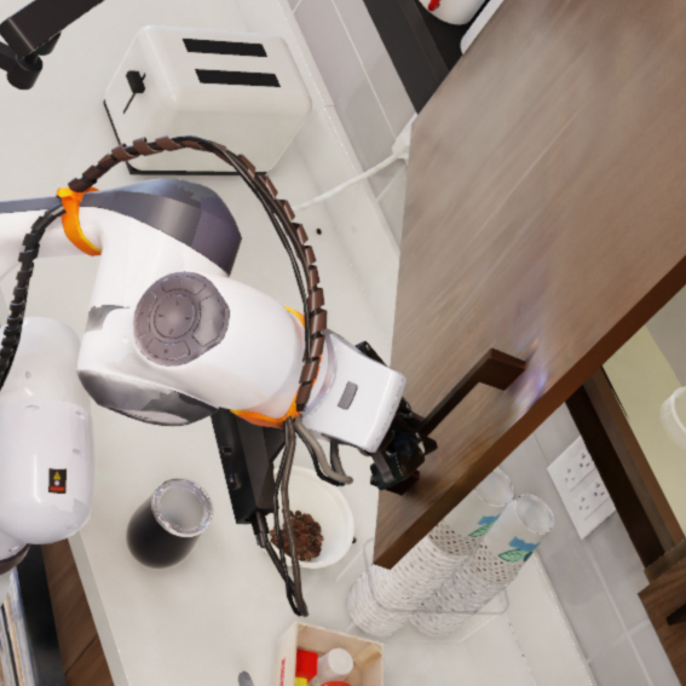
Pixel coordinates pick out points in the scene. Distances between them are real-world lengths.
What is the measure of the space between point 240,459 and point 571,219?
0.34m

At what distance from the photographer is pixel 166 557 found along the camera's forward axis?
199.8 cm

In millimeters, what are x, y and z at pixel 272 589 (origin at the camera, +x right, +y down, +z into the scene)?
(-92, 328, 2112)

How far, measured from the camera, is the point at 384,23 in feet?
6.17

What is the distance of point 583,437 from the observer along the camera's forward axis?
1.66 metres

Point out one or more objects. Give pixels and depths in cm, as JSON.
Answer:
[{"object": "black tumbler", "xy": [145, 528], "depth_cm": 198.3}]

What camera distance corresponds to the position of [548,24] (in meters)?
1.52

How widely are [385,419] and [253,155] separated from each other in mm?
1360

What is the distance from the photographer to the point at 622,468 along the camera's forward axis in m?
1.61

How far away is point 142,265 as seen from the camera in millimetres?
1171

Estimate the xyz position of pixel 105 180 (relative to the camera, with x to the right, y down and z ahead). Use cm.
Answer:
(-35.4, -24.4, 238.8)

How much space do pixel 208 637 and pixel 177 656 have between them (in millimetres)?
53

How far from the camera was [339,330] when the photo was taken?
95.85 inches

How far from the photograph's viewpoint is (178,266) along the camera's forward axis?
3.849ft
